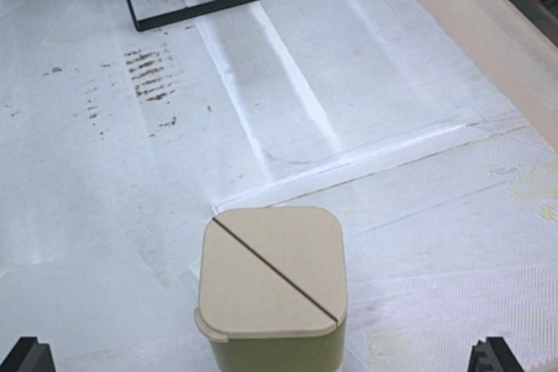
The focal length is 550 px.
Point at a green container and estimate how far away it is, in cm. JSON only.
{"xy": [274, 313], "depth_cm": 21.1}
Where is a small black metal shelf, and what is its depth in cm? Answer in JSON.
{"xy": [171, 16], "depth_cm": 52.3}
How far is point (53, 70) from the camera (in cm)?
49.3
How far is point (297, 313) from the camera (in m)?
0.210
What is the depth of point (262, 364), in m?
0.233
